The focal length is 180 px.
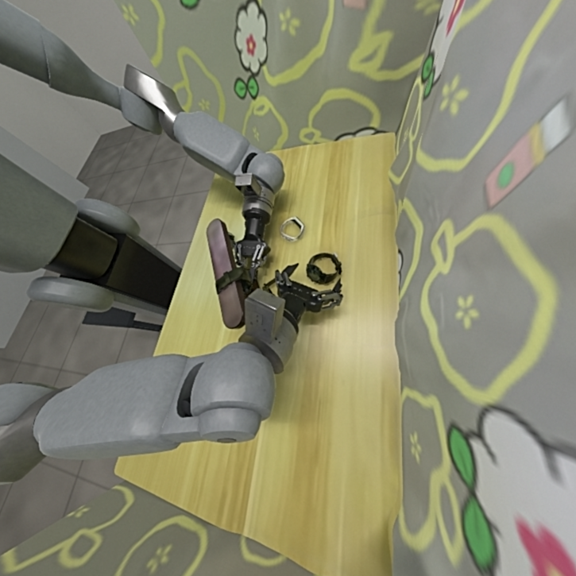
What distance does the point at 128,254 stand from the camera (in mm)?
494

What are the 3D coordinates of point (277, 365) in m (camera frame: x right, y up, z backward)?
(-0.015, -0.103, -0.239)

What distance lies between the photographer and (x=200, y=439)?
0.605 ft

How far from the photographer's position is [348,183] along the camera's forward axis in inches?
21.19

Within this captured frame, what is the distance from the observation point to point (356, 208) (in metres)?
0.504

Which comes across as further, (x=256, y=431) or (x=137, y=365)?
(x=137, y=365)

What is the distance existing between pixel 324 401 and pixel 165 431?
285 millimetres

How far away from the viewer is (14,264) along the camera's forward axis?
0.319 meters

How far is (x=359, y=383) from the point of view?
1.195ft

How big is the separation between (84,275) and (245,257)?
15.31 inches

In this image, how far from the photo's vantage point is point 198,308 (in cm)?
50.4

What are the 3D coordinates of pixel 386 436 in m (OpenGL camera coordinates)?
(0.175, -0.265, -0.328)

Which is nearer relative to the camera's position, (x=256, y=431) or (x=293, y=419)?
(x=256, y=431)

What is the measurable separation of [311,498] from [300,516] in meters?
0.033

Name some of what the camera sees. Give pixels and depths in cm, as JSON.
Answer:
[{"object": "dark watch", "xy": [315, 272], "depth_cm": 42.4}, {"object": "watch stand", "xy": [216, 230], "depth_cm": 38.3}]

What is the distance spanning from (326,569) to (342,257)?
0.562 m

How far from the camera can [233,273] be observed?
0.325 meters

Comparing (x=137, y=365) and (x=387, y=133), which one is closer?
(x=137, y=365)
